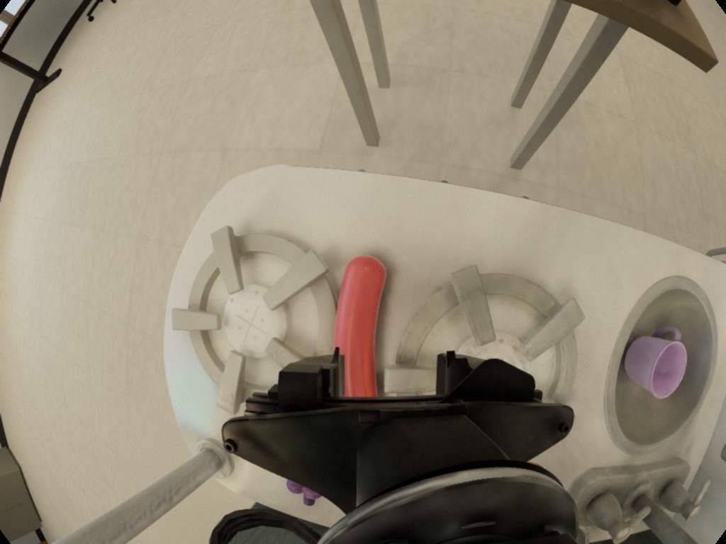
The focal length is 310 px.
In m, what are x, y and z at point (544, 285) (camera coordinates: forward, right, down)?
(0.186, 0.125, 0.009)

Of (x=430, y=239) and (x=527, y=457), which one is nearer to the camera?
(x=527, y=457)

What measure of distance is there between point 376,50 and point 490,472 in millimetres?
772

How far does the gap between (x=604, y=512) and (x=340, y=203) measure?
12.49 inches

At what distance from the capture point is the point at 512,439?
69 millimetres

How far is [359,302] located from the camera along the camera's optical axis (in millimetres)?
182

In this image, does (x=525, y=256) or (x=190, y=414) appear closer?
(x=525, y=256)

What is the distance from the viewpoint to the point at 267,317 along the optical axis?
206mm

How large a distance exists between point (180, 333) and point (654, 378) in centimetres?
44.8

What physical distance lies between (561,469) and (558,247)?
6.91 inches

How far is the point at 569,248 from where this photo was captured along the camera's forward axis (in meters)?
0.184

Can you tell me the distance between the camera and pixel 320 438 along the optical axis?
0.069 m

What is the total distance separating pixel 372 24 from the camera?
49.6cm

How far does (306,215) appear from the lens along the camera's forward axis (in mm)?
218

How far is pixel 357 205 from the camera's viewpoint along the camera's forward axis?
212 millimetres

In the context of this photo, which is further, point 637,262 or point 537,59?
point 537,59

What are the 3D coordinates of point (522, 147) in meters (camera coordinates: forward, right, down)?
(0.570, 0.347, -0.271)
